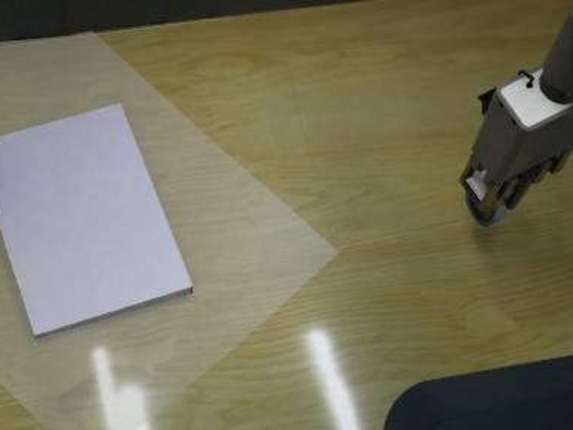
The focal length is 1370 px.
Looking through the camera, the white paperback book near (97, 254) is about 1231mm away.
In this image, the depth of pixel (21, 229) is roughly 1240mm.
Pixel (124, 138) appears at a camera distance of 1297mm.
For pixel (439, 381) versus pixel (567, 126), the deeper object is pixel (567, 126).
